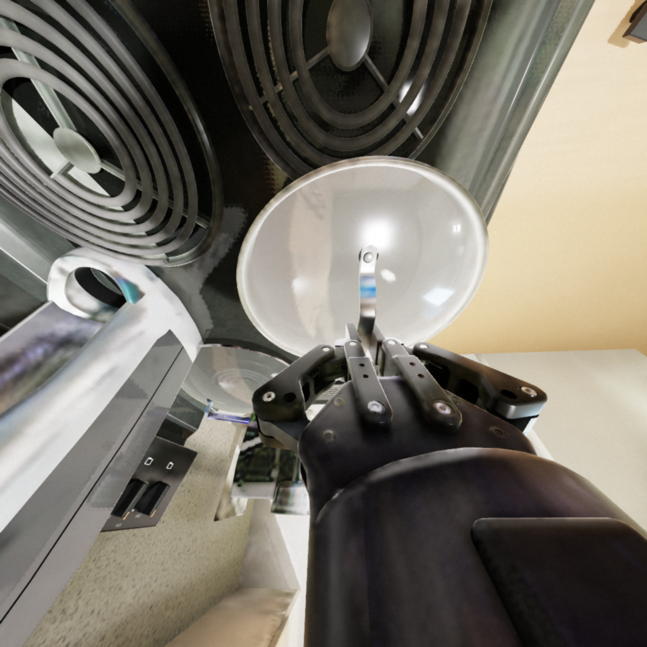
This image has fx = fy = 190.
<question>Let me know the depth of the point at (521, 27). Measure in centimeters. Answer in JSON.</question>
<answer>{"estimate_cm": 12.6}</answer>
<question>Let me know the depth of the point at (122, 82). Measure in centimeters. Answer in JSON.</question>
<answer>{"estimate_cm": 13.3}</answer>
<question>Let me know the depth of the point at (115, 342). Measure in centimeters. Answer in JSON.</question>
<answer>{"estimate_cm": 21.0}</answer>
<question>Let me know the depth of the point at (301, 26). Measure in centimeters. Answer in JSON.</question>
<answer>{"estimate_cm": 11.8}</answer>
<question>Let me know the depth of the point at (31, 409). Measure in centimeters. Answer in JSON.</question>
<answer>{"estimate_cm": 15.2}</answer>
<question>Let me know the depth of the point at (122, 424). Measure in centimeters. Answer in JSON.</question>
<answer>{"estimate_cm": 21.1}</answer>
